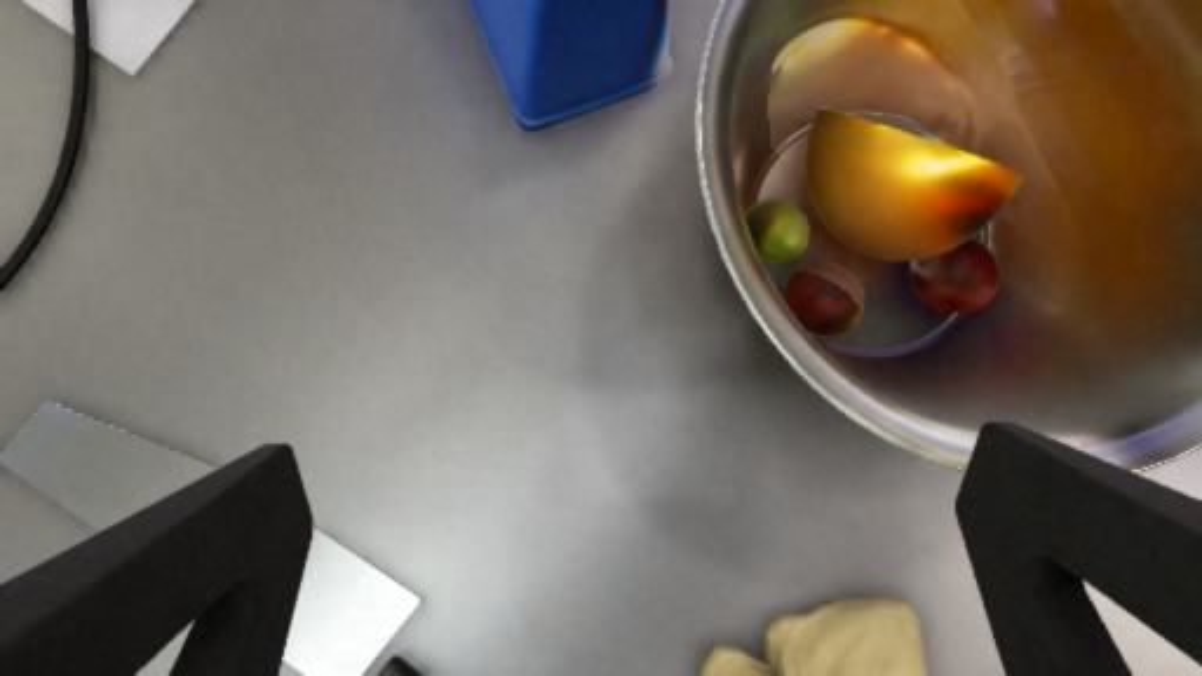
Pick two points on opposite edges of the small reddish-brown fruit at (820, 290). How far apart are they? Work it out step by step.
True size ≈ 2.9 cm
Opposite edges: (802, 265), (849, 330)
Size in the image = √((849 - 802)² + (330 - 265)²) = 80 px
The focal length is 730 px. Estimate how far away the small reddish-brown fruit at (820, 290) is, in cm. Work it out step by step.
Depth = focal length × true size / size in the image = 730 × 2.9 / 80 = 26.5 cm
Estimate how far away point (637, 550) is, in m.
0.277
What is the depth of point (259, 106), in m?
0.284
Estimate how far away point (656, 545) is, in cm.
27.7
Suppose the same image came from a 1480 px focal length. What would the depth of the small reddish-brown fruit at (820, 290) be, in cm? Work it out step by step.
Depth = focal length × true size / size in the image = 1480 × 2.9 / 80 = 53.6 cm
